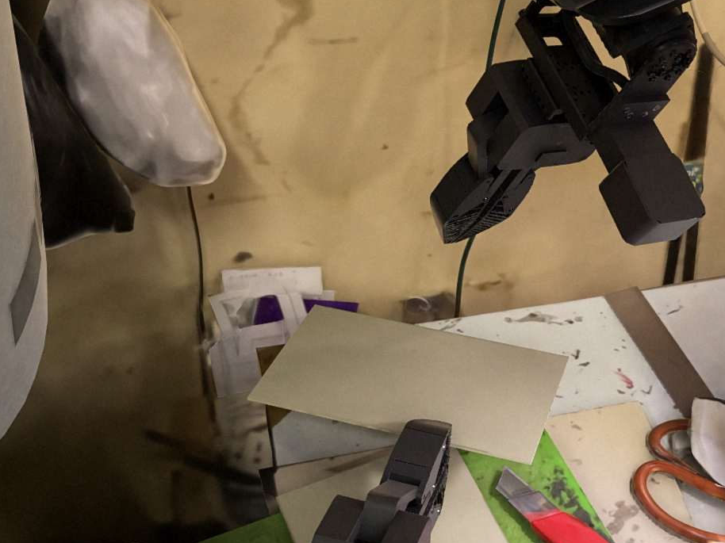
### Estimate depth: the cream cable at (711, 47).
around 90.0 centimetres

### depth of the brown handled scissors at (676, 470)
around 86.1 centimetres

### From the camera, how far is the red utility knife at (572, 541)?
around 80.5 centimetres

